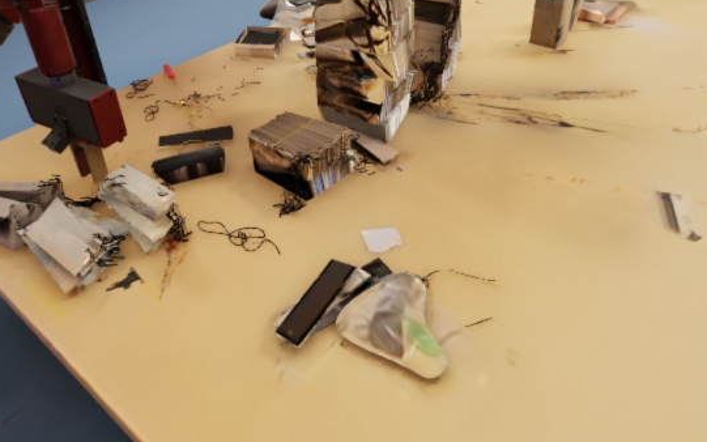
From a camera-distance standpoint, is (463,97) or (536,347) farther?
(463,97)

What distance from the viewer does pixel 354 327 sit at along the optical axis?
1.979ft

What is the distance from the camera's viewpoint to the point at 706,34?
1245 millimetres

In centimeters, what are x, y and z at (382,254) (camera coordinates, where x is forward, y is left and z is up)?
(70.9, -3.6, -4.3)

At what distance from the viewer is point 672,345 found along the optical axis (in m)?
0.609

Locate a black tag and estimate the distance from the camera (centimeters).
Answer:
(307, 307), 61.6 centimeters

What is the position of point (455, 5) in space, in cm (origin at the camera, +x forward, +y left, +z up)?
(95.4, -17.9, 38.0)

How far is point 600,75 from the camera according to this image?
1.096m

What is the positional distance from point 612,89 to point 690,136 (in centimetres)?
17.9

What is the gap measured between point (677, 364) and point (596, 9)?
980mm

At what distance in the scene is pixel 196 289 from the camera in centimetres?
65.9

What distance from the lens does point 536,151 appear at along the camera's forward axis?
2.923 feet

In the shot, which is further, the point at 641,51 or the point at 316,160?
the point at 641,51

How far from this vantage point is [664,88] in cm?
105.3

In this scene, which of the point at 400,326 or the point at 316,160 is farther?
the point at 316,160

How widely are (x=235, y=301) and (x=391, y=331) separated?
0.619ft

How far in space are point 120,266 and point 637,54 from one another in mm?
1097

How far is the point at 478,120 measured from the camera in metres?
0.963
